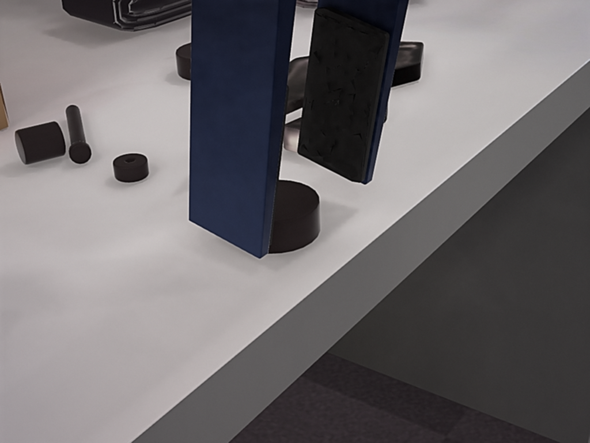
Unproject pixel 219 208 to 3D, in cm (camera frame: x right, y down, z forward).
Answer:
(-2.1, -0.4, 26.6)

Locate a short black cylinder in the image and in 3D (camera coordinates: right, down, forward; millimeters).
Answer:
[134, 171], at (-55, -17, 325)

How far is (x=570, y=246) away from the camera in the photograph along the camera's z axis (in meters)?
1.098

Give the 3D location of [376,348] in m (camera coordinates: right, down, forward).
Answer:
(0.115, 0.179, 1.349)

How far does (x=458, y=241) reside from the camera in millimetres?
1187

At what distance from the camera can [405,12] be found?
27.4 centimetres

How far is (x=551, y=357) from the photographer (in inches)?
46.43

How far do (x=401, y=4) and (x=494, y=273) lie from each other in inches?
36.98

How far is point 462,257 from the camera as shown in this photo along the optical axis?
1194 millimetres

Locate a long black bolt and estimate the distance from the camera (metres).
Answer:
[75, 127], 0.356 metres

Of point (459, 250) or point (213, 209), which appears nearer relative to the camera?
point (213, 209)

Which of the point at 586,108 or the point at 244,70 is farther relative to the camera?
the point at 586,108

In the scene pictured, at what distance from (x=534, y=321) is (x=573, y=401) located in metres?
0.115

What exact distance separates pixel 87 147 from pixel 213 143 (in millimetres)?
100

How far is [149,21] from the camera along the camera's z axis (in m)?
0.479

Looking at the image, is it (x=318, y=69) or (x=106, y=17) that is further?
(x=106, y=17)

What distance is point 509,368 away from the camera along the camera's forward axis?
1.225m

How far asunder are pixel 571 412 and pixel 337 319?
0.995 m

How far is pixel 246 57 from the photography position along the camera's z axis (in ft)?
0.765
